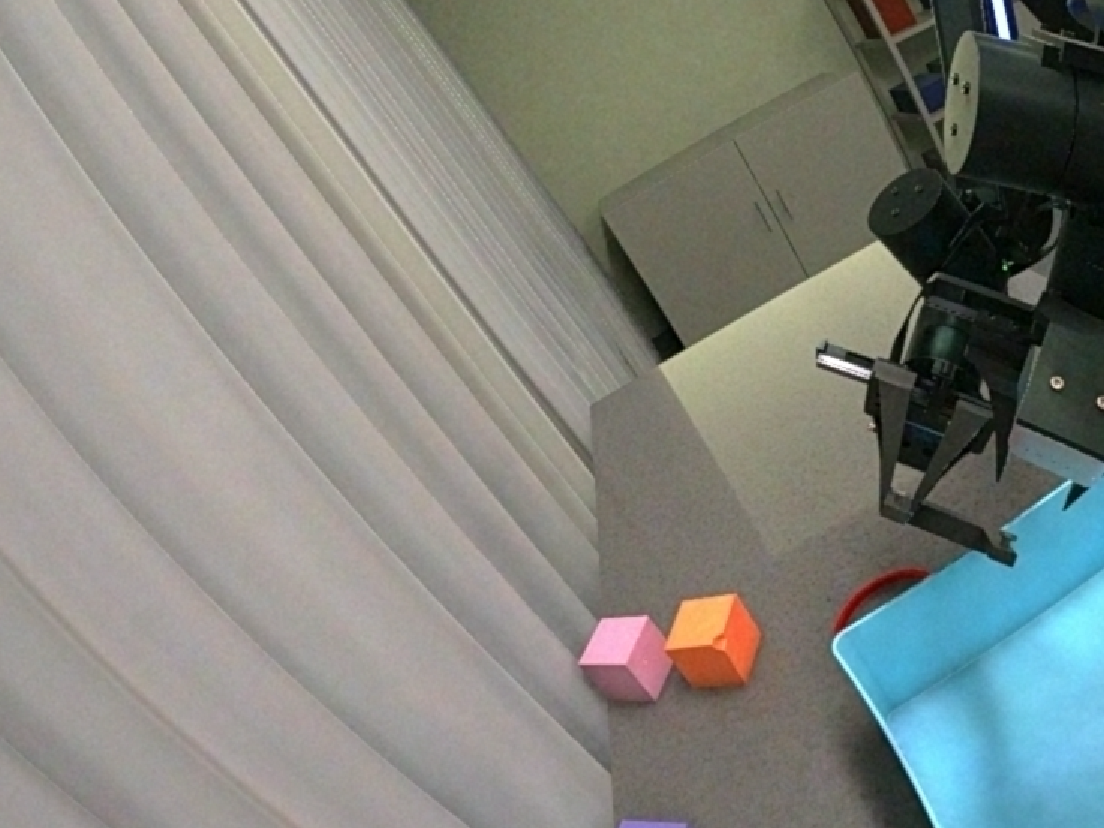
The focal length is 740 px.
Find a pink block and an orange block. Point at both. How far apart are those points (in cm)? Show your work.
Pink block: at (625, 670), depth ≈ 68.3 cm
Orange block: at (722, 640), depth ≈ 63.7 cm
Gap across the image ≈ 9.1 cm
Depth gap = 68.3 - 63.7 = 4.6 cm
Total distance = sqrt(gap across the image^2 + depth gap^2) = sqrt(9.1^2 + 4.6^2) = 10.2 cm
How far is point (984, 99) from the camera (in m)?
0.217
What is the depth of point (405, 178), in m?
1.080
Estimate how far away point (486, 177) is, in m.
1.814
